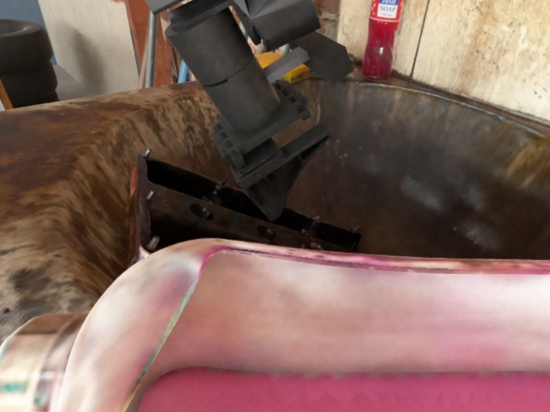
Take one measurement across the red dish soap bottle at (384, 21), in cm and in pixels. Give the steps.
Physical size ≈ 5.7 cm
Edge pixels: (369, 19), (399, 24)
Size in the image = √((399 - 369)² + (24 - 19)²) = 30 px
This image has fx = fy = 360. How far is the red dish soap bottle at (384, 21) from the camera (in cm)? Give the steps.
Distance = focal length × physical size / size in the image = 360 × 5.7 / 30 = 68.4 cm
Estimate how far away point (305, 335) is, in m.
0.17
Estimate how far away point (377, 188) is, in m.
0.72
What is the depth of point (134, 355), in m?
0.09
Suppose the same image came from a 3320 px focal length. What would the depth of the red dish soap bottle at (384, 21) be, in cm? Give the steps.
Distance = focal length × physical size / size in the image = 3320 × 5.7 / 30 = 630.8 cm
